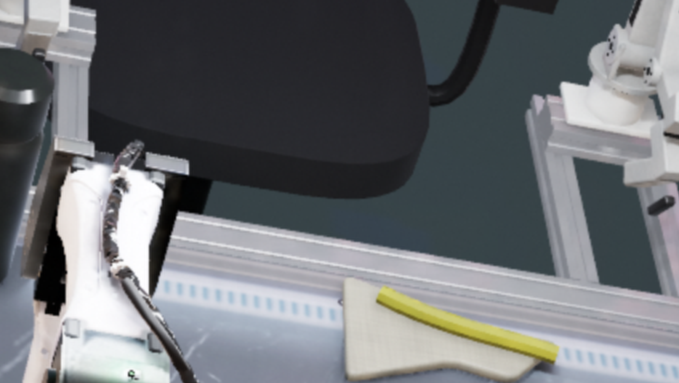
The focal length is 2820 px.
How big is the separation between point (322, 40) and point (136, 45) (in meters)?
0.247

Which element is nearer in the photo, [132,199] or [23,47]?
[132,199]

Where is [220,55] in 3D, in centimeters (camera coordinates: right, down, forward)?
(-14.2, -16.1, 334.5)

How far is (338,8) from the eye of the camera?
3.496 metres

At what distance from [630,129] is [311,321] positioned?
480 mm

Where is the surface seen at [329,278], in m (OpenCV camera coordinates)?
(-0.010, 0.079, 2.590)

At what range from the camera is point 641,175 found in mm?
2697

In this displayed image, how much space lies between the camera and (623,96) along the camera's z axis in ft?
9.253

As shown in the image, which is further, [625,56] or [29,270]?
[625,56]

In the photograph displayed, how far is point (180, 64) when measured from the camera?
3307mm

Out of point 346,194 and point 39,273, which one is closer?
point 39,273

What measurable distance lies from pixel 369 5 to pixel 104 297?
1819 mm

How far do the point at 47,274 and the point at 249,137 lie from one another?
133.7 cm

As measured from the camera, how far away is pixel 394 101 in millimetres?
3367

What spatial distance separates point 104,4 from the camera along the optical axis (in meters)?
3.366

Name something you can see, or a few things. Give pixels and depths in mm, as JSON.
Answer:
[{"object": "cream wedge", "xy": [370, 335], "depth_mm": 2519}, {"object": "yellow curved strip", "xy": [508, 338], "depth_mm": 2546}]

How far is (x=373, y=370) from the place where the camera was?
2.483 metres

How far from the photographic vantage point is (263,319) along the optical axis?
2.516 m
